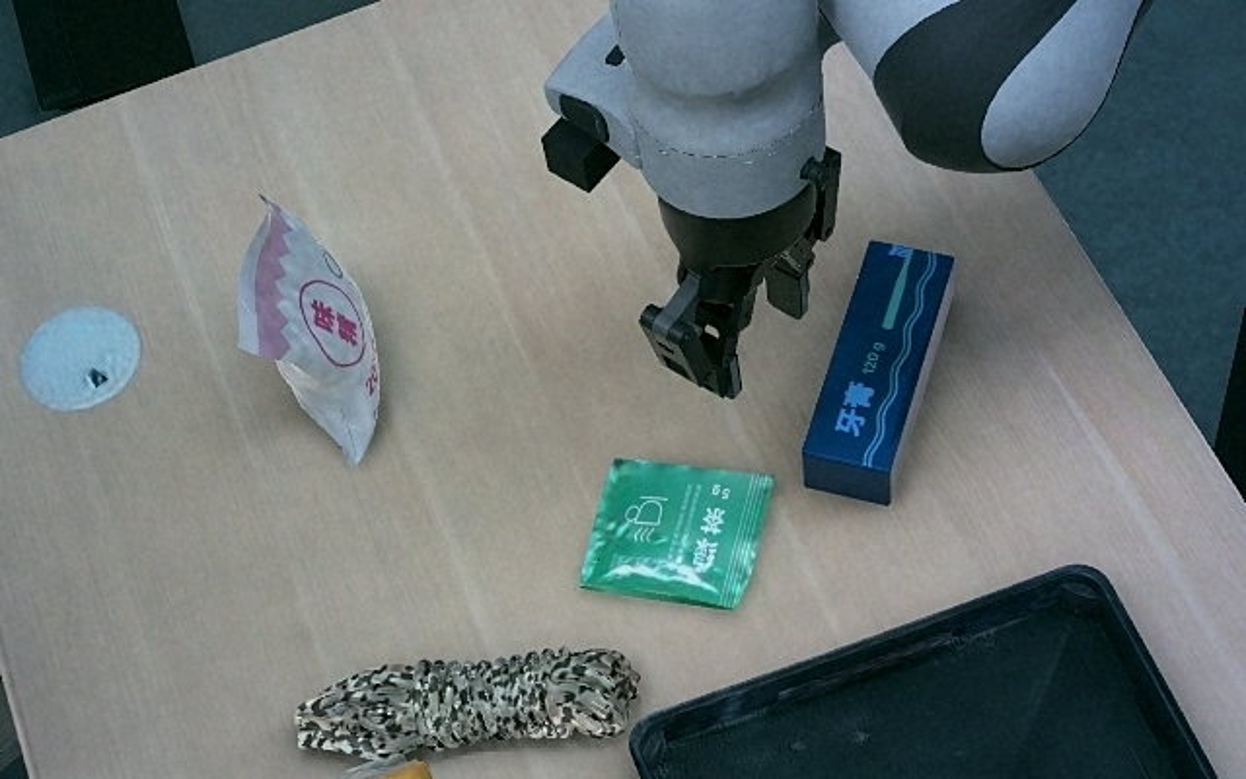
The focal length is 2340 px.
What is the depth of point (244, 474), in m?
1.404
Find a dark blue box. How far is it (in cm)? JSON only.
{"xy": [859, 456], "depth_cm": 132.1}
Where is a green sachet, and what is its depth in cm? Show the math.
Position in the image: (635, 536)
Endpoints: (594, 520), (759, 544)
Span in the image = sqrt((759 - 594)^2 + (544 - 520)^2) = 167 px
Physical span ≈ 9.8 cm
Depth = focal length * physical span / span in the image = 2340 * 9.8 / 167 = 137.3 cm
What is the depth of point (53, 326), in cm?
147.4
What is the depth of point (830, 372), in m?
1.353
